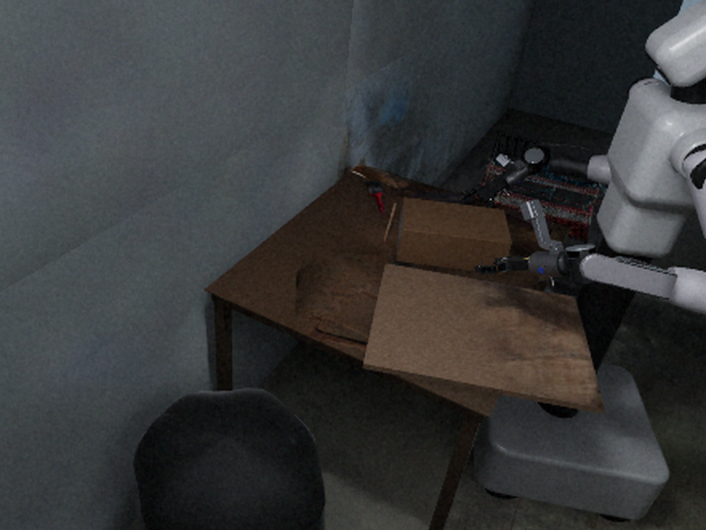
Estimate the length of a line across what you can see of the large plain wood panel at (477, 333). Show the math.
True size ≈ 52.9 cm
Edge pixels: (374, 314), (590, 355)
Size in the image = √((590 - 374)² + (355 - 314)²) = 220 px
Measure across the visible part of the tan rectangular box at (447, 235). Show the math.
True size ≈ 31.8 cm
Edge pixels: (398, 229), (512, 243)
Size in the image = √((512 - 398)² + (243 - 229)²) = 115 px
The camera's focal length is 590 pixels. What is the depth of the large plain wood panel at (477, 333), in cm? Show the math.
Distance from the camera = focal length · true size / size in the image = 590 · 52.9 / 220 = 141.9 cm
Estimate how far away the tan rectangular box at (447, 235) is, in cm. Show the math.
Distance from the camera = focal length · true size / size in the image = 590 · 31.8 / 115 = 163.1 cm
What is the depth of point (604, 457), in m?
1.736
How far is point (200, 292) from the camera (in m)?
1.665
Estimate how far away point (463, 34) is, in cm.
306.0
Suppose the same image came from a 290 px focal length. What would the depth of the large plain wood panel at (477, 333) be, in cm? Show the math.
Distance from the camera = focal length · true size / size in the image = 290 · 52.9 / 220 = 69.7 cm
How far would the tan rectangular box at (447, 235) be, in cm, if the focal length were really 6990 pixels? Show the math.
Distance from the camera = focal length · true size / size in the image = 6990 · 31.8 / 115 = 1932.9 cm
